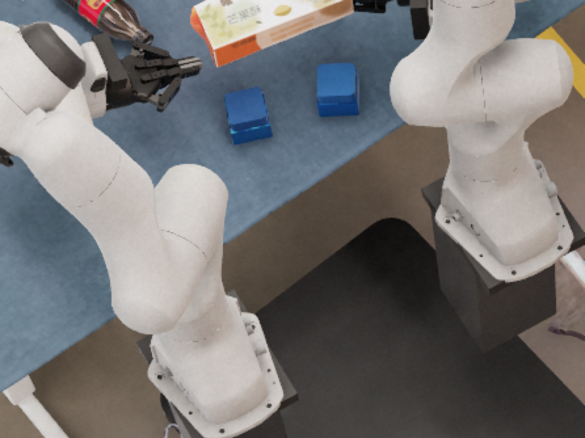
Prompt: Do you know how wide the blue box near (332, 76) is?
Response: roughly 0.07 m

